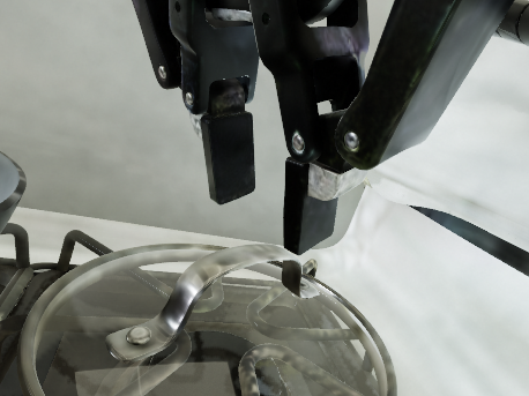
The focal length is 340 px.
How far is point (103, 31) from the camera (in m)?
0.285
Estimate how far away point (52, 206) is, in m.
0.327
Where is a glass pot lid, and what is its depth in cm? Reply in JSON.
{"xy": [119, 373], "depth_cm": 12.0}
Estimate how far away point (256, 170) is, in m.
0.379
